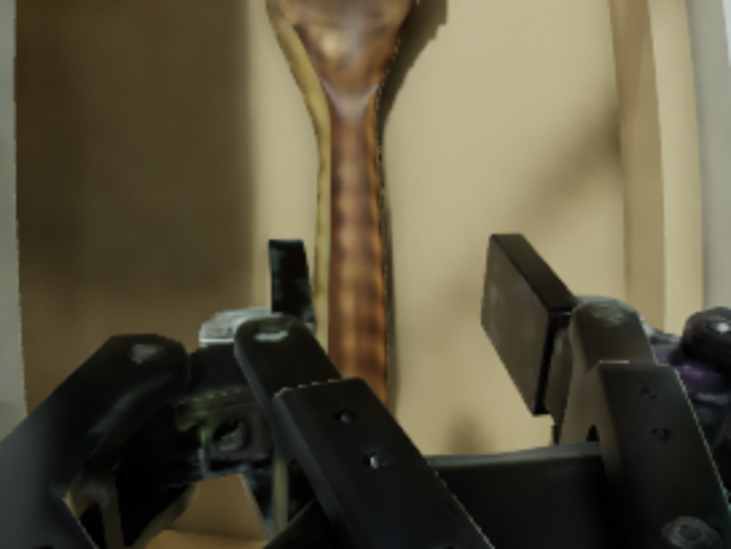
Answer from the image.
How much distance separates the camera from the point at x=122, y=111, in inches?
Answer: 14.8in
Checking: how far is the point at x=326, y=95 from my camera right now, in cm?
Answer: 33.8cm
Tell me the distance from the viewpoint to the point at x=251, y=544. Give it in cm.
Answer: 37.7cm
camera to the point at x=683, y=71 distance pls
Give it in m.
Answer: 0.233m
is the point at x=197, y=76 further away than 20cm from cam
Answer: Yes
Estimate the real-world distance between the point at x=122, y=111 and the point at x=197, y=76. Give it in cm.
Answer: 4.3cm
